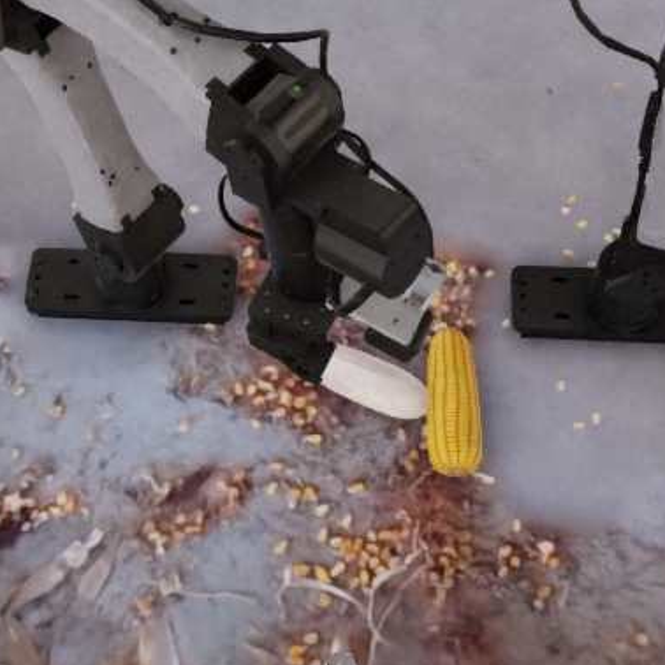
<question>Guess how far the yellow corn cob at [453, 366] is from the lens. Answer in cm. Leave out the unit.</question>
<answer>120.0</answer>
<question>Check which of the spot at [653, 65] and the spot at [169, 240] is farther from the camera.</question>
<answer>spot at [169, 240]</answer>
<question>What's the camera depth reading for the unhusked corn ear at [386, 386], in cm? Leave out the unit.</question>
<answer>118.9</answer>
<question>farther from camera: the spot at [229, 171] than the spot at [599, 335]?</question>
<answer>No.</answer>
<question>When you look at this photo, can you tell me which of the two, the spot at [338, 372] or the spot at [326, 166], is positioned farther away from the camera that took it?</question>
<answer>spot at [338, 372]</answer>
